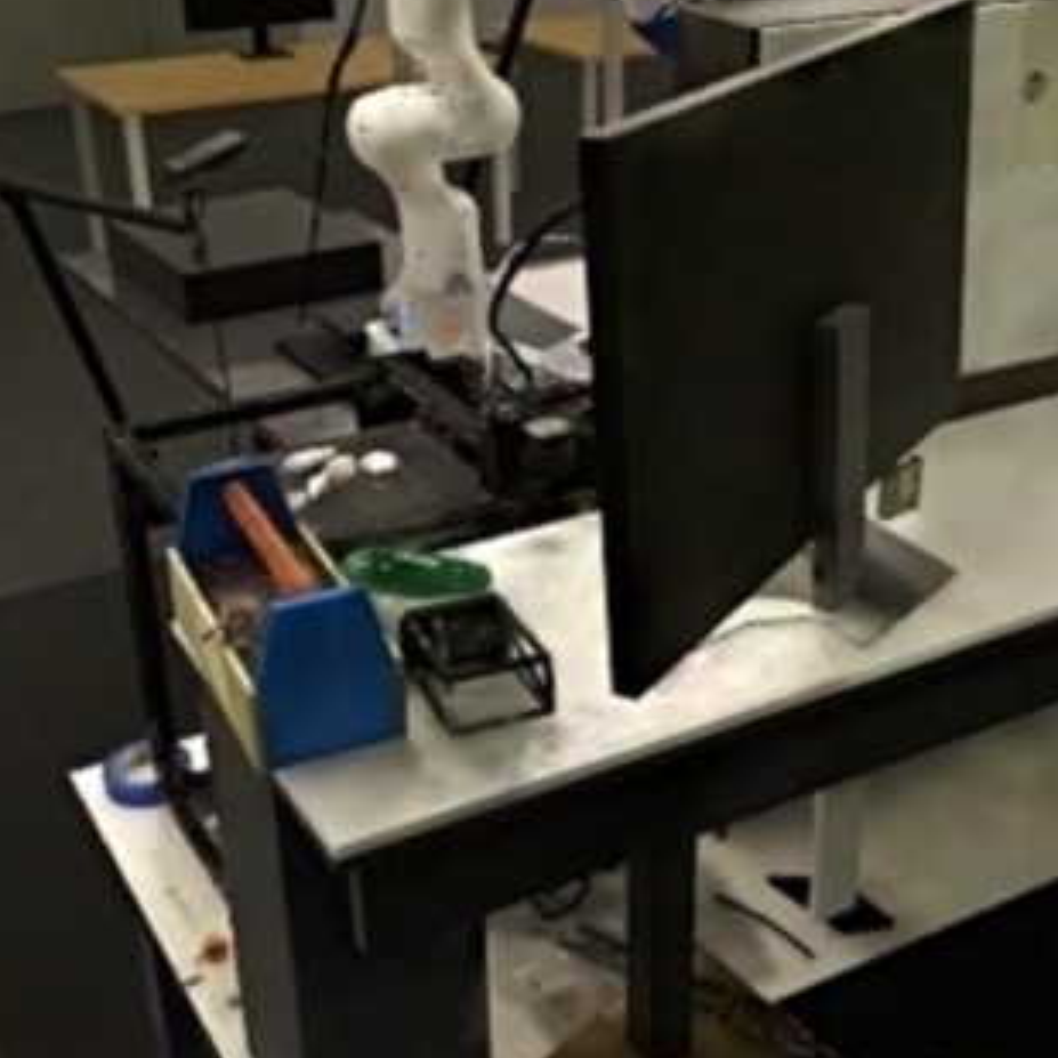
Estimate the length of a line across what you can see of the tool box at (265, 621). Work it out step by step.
Actual span ~ 13.3 cm
Edges: (195, 658), (345, 579)
Apparent span = sqrt((345 - 195)**2 + (658 - 579)**2) = 170 px
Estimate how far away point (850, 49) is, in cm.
122.5
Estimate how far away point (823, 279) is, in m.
1.259
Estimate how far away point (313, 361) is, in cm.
257.7
